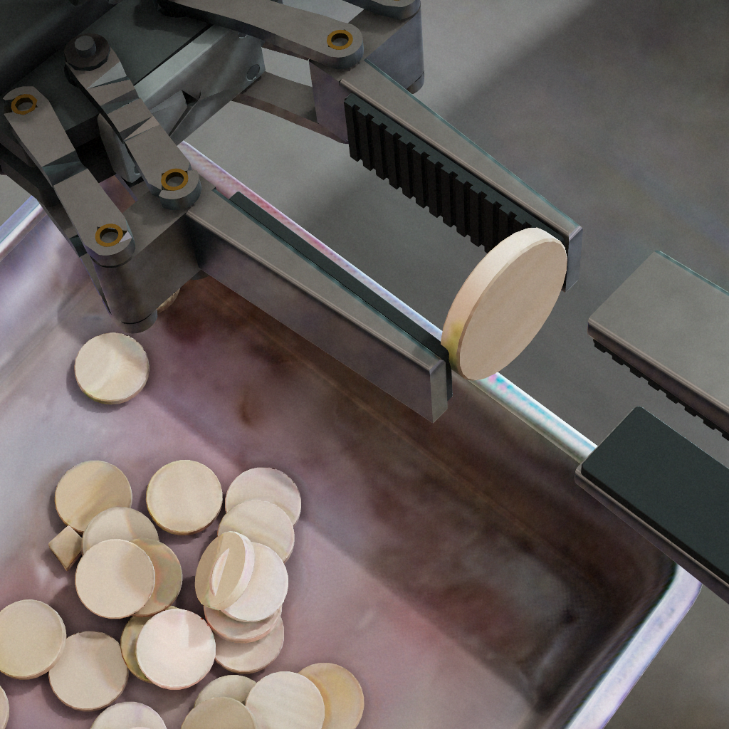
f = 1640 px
**Question:** Is the distance from the camera to the wooden disc at (527, 289) greater than the distance to the wood chip at (67, 553)? (yes/no)
**Answer:** No

**Question:** I need to know if pixel (36, 431) is closer than 20 inches to the camera. (yes/no)
**Answer:** No

**Question:** So how far away from us is pixel (0, 604) in this picture?
**Answer:** 29 inches

**Question:** Please give distance of pixel (560, 659) from the wooden disc at (527, 289).
**Answer:** 17 inches

**Question:** Depth reading at pixel (397, 713)?
**Answer:** 29 inches

**Question:** How far is pixel (560, 659) from where the picture was taken?
**Answer:** 29 inches

**Question:** Checking: how far is pixel (421, 624) from the wood chip at (67, 553)?
**Answer:** 6 inches

**Question:** Not the pixel distance, the real one: how far is pixel (397, 713) from pixel (78, 690)?
**Answer:** 6 inches

